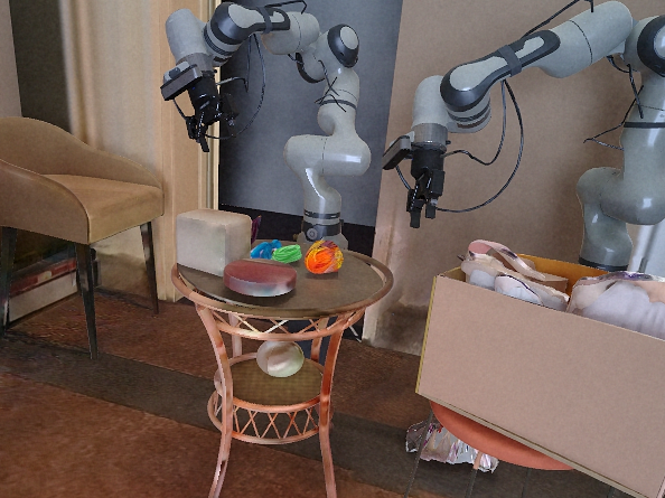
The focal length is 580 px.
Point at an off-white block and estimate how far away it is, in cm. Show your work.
Location: (204, 252)
Endpoints: (175, 241), (250, 243)
Span in the image = √((250 − 175)² + (243 − 241)²) = 75 px
Actual span ≈ 15.5 cm
Distance from the camera = focal length × actual span / span in the image = 580 × 15.5 / 75 = 119.9 cm
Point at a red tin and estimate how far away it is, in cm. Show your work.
Location: (263, 282)
Endpoints: (222, 277), (296, 277)
Span in the image = 296 − 222 = 74 px
Actual span ≈ 14.0 cm
Distance from the camera = focal length × actual span / span in the image = 580 × 14.0 / 74 = 109.7 cm
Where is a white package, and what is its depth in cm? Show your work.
Location: (513, 288)
Endpoints: (495, 281), (536, 293)
Span in the image = √((536 − 495)² + (293 − 281)²) = 43 px
Actual span ≈ 5.9 cm
Distance from the camera = focal length × actual span / span in the image = 580 × 5.9 / 43 = 79.6 cm
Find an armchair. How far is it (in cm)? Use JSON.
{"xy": [82, 186], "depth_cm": 199.1}
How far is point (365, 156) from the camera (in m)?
1.628
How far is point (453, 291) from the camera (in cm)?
89.6
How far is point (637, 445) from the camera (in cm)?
76.0
